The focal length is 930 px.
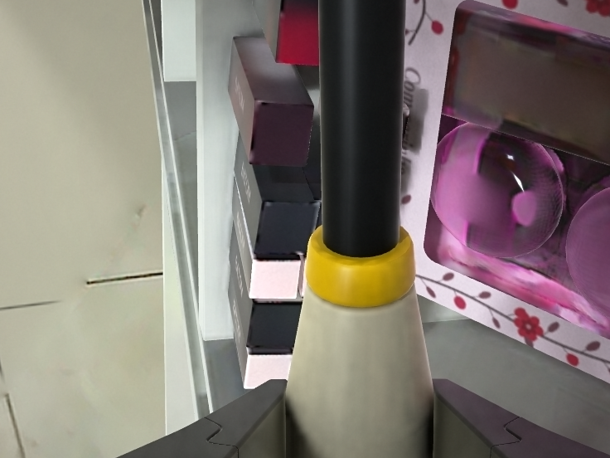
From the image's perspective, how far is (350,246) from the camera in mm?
162

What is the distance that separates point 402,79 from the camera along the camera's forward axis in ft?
0.496

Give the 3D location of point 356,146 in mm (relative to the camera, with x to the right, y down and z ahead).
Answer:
(9, -14, 152)

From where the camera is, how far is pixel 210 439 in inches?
5.94

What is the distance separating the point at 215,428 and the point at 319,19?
0.069m

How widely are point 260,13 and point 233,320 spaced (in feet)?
0.499

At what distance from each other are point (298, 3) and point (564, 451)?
225 mm

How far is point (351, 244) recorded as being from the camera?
0.530 ft

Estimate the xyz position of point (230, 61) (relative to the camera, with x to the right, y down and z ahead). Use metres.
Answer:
(-0.032, -0.073, 0.404)

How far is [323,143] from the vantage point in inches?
6.17

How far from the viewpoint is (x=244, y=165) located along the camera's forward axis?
40.7cm

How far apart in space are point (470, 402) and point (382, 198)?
45mm

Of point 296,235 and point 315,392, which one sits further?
point 296,235

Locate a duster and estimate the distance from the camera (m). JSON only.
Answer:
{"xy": [371, 353], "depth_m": 0.167}

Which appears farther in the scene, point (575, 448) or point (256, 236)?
point (256, 236)

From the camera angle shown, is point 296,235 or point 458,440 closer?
point 458,440

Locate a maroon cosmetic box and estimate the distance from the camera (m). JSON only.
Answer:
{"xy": [278, 109], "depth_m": 0.347}

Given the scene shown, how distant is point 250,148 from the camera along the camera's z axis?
354mm

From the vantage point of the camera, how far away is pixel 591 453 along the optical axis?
0.139 meters
